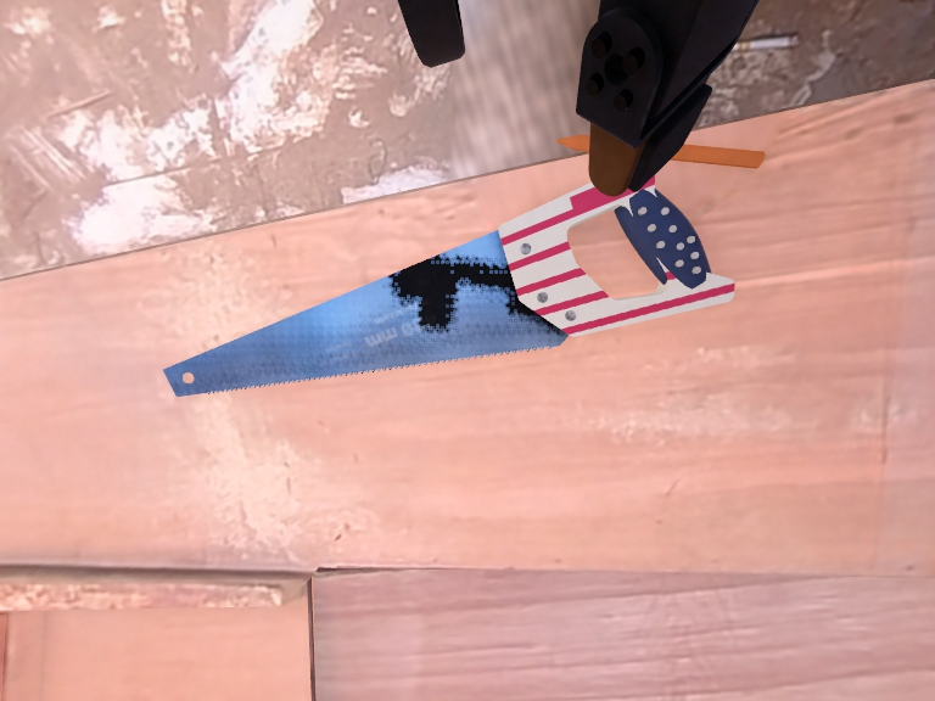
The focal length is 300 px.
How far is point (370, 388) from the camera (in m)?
0.317
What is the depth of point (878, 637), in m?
0.300
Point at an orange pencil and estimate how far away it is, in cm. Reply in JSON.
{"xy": [732, 160], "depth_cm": 22.5}
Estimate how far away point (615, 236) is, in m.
0.253
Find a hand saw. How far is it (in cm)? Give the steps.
Pixel: (470, 303)
Edges: (163, 372), (696, 232)
Apparent size = √((696 - 163)² + (372 - 232)²) = 551 px
Real size ≈ 53.3 cm
Distance from the camera = focal length × real size / apparent size = 300 × 53.3 / 551 = 29.0 cm
